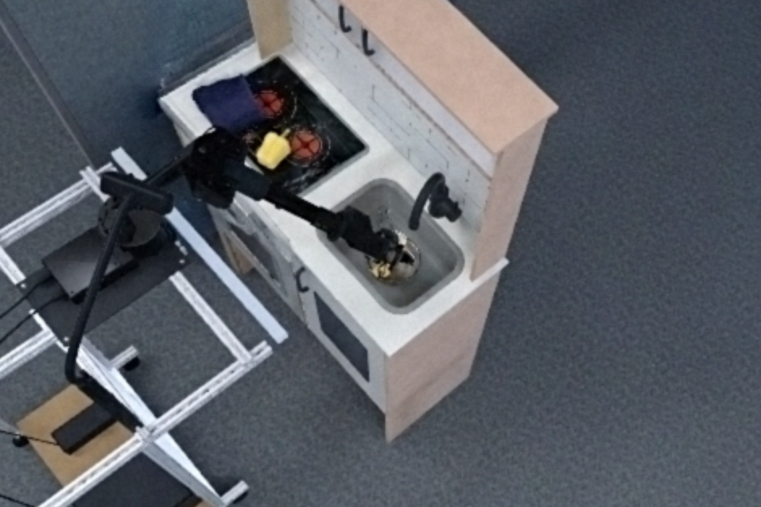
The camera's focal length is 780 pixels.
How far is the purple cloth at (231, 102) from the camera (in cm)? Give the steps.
True size ≈ 9.5 cm
Edge pixels: (207, 118), (250, 91)
Apparent size = √((250 - 207)² + (118 - 91)²) = 51 px
Depth = focal length · true size / apparent size = 780 · 9.5 / 51 = 145.3 cm
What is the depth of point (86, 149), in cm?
159.5
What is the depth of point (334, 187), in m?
1.416
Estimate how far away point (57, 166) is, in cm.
212.9
